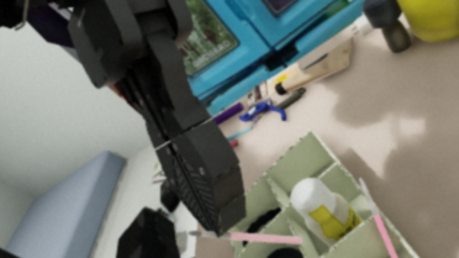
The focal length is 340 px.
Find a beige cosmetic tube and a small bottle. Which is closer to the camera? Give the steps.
Beige cosmetic tube: pixel (339, 61), depth ≈ 56.6 cm
Small bottle: pixel (314, 196), depth ≈ 31.3 cm
Compare the depths: 31.3 < 56.6
Closer: small bottle
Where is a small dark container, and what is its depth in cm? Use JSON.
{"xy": [375, 11], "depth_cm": 45.5}
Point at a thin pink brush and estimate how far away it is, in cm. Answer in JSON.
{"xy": [265, 238], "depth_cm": 25.4}
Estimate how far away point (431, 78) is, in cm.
43.0
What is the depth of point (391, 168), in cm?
38.6
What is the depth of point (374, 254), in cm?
32.0
